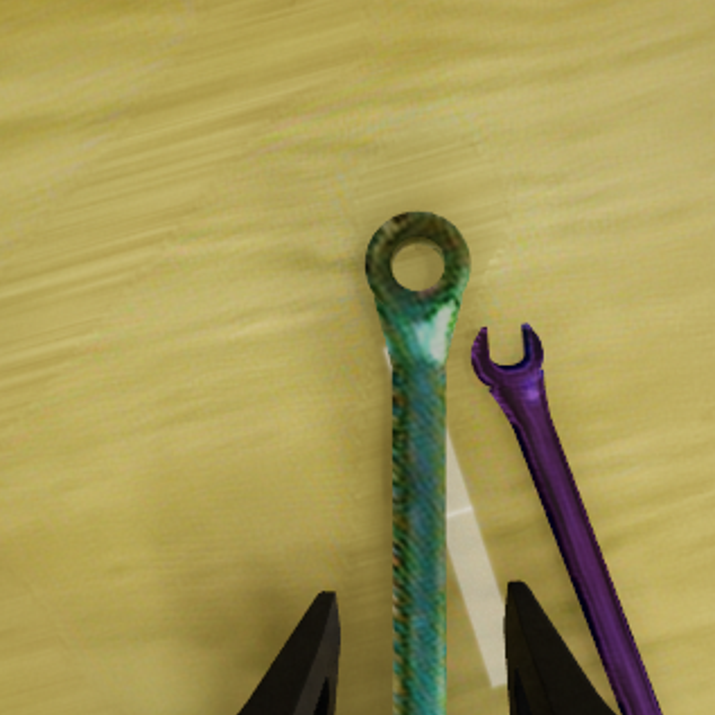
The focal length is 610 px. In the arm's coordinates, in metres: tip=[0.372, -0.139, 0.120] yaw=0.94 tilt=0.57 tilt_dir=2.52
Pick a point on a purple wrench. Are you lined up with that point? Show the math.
Purple wrench: pixel (594, 598)
Going straight down, the gripper lands at: (422, 569)
Error right in the picture ≈ 0.042 m
Error up in the picture ≈ -0.008 m
Picture right, in the arm's axes = (cos(yaw), sin(yaw)) = (cos(0.94), sin(0.94)) = (0.590, 0.808)
Picture up, in the arm's axes = (-sin(yaw), cos(yaw)) = (-0.808, 0.590)
Move = error right * picture right + error up * picture up = 0.042 * (0.590, 0.808) + (-0.008) * (-0.808, 0.590) = (0.031, 0.029) m
Target = tip + move = (0.372, -0.139) + (0.031, 0.029) = (0.403, -0.110) m
Distance to move = sqrt(0.031^2 + 0.029^2) = 0.042 m
Lined up (within 0.02 m)? 0.042 >= 0.02, so no
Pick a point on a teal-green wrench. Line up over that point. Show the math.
Teal-green wrench: pixel (416, 675)
Going straight down, the gripper lands at: (422, 569)
Error right in the picture ≈ -0.002 m
Error up in the picture ≈ -0.026 m
Picture right, in the arm's axes = (cos(yaw), sin(yaw)) = (cos(0.94), sin(0.94)) = (0.590, 0.808)
Picture up, in the arm's axes = (-sin(yaw), cos(yaw)) = (-0.808, 0.590)
Move = error right * picture right + error up * picture up = -0.002 * (0.590, 0.808) + (-0.026) * (-0.808, 0.590) = (0.020, -0.017) m
Target = tip + move = (0.372, -0.139) + (0.020, -0.017) = (0.392, -0.156) m
Distance to move = sqrt(0.020^2 + (-0.017)^2) = 0.026 m
Lined up before the move (within 0.02 m)? 0.026 >= 0.02, so no
